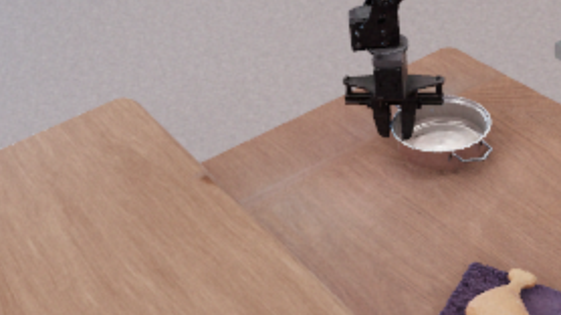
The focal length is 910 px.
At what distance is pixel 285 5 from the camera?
8.713ft

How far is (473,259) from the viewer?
2.734 feet

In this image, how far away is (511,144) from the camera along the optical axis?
959mm

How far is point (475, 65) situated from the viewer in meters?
1.088

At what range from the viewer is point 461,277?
32.17 inches

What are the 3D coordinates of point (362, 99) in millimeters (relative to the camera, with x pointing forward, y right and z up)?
(954, 84, 60)

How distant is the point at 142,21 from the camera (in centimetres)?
270.6

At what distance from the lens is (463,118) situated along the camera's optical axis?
993 millimetres

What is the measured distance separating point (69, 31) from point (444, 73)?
1861mm

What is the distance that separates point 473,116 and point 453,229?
16.3 cm

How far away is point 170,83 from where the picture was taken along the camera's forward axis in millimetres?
2388

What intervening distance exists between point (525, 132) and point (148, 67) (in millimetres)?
1639

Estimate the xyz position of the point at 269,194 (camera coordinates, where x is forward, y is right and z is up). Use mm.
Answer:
(945, -12, -38)

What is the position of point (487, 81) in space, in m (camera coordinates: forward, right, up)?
(1.058, 0.234, 0.087)

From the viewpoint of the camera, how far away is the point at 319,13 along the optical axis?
2585mm
